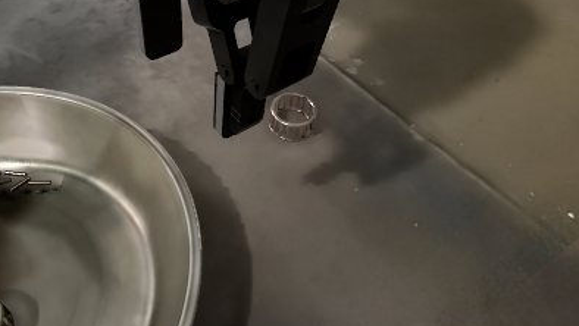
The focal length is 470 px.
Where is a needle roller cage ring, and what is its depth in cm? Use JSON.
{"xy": [293, 125], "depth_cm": 33.0}
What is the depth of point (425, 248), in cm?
29.8
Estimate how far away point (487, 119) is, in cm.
38.0
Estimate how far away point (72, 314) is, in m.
0.244
